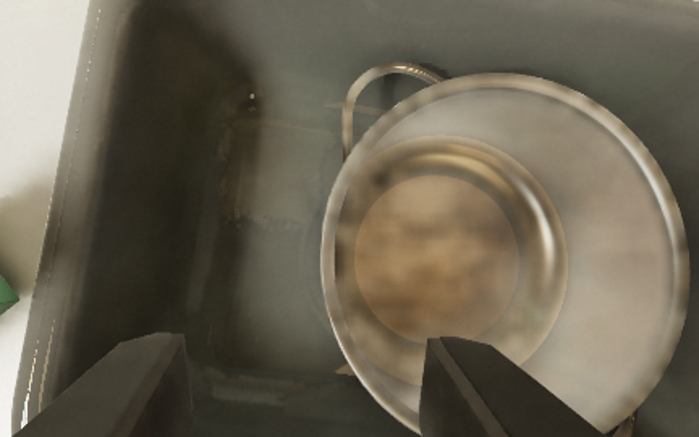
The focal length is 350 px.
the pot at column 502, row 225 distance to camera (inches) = 7.0
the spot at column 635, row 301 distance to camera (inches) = 5.6
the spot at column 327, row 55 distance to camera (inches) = 5.6
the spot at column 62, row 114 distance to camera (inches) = 3.5
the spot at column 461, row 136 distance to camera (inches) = 6.6
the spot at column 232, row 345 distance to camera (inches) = 5.8
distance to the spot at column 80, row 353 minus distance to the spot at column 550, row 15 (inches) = -1.6
